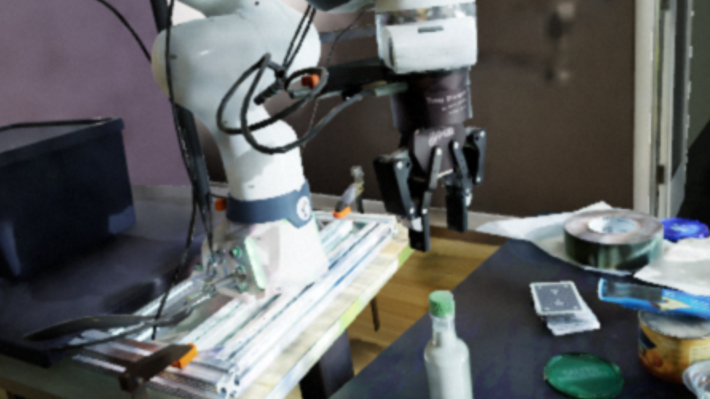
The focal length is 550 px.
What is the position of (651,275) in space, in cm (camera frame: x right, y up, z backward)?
(45.7, -11.7, -86.6)

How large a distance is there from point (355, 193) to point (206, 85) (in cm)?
47.9

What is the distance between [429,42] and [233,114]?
0.36m

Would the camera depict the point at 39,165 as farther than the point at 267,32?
Yes

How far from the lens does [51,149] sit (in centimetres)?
101.3

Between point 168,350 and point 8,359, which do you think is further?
point 8,359

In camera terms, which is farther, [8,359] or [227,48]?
[8,359]

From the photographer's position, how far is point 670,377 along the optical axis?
0.65m

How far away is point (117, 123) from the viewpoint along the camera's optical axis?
1134mm

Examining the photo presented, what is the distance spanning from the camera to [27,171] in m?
0.99

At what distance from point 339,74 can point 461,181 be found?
0.526ft

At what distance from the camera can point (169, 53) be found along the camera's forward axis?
65.5cm

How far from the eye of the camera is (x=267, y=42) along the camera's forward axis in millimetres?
724

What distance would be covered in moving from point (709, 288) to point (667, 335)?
24.0 centimetres

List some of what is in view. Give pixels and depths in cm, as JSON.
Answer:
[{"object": "green lid", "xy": [595, 375], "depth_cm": 66.9}, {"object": "black storage bin", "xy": [40, 195], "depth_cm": 101.3}, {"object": "tin", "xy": [653, 345], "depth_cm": 65.2}, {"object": "green capped bottle", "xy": [444, 375], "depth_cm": 58.3}]

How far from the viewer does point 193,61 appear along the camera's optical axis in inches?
25.75

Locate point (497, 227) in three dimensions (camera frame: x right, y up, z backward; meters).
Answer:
(0.276, -0.054, -1.086)

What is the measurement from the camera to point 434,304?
1.870 ft
